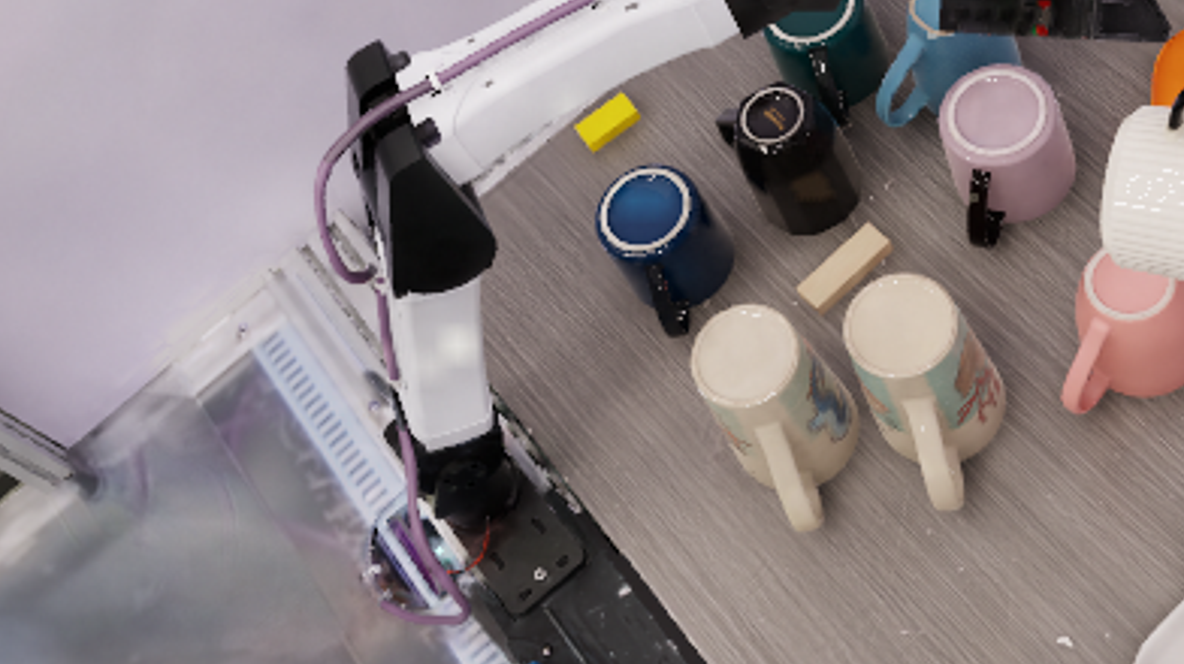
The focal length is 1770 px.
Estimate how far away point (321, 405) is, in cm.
142.9
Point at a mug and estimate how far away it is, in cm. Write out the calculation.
Pixel: (904, 366)
Edges: (876, 419), (984, 352)
Size in the image = √((984 - 876)² + (419 - 352)²) = 127 px
Real size ≈ 8.6 cm
Depth = focal length · real size / size in the image = 1770 · 8.6 / 127 = 119.9 cm
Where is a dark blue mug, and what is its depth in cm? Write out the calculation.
Pixel: (647, 249)
Edges: (619, 178), (709, 298)
Size in the image = √((709 - 619)² + (298 - 178)²) = 150 px
Real size ≈ 11.6 cm
Depth = focal length · real size / size in the image = 1770 · 11.6 / 150 = 136.9 cm
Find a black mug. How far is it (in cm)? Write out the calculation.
Pixel: (789, 125)
Edges: (748, 183), (842, 133)
Size in the image = √((842 - 748)² + (183 - 133)²) = 106 px
Real size ≈ 7.9 cm
Depth = focal length · real size / size in the image = 1770 · 7.9 / 106 = 131.9 cm
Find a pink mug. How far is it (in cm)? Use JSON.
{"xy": [1158, 348], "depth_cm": 114.8}
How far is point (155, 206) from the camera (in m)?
1.400
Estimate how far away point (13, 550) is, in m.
1.463
